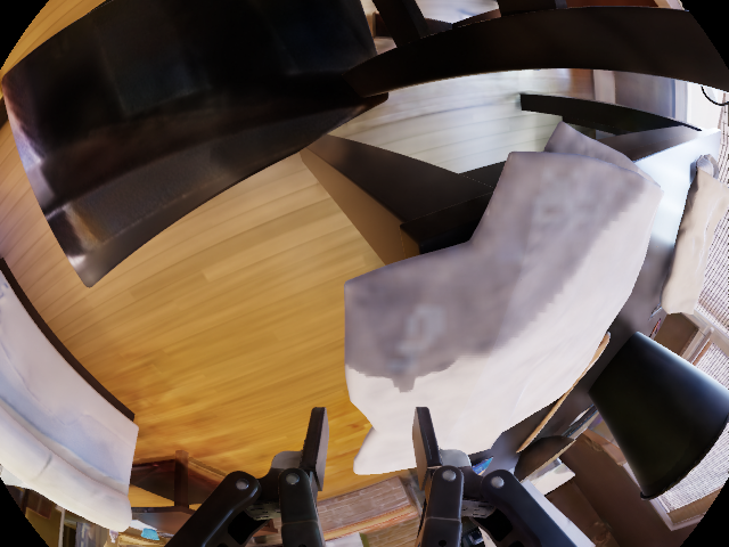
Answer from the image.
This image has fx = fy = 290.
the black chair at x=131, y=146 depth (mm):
267
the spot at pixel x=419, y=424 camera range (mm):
115
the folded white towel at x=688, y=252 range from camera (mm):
241
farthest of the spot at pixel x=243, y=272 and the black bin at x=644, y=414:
spot at pixel x=243, y=272
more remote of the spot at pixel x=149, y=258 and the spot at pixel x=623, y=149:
spot at pixel x=149, y=258
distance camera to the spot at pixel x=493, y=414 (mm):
201
